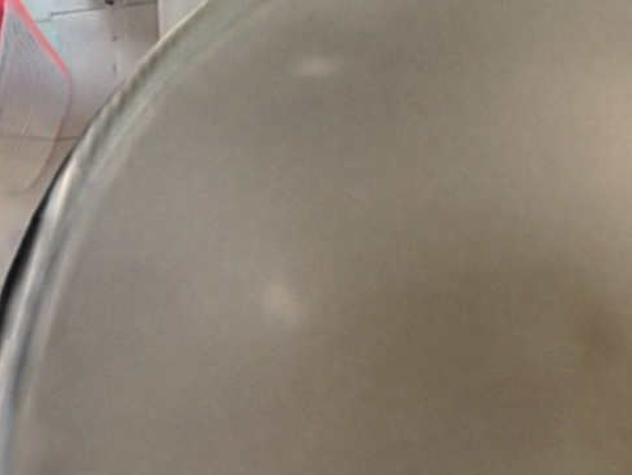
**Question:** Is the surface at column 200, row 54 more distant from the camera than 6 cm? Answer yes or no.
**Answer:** yes

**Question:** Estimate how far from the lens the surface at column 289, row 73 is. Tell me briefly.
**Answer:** Maybe 12.6 cm.

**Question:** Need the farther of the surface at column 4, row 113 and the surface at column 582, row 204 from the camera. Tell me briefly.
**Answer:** The surface at column 4, row 113, by depth.

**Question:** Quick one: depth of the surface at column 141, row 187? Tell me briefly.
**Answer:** 11.8 cm, roughly.

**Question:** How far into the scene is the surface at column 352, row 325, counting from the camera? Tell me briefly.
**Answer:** 10.2 cm.

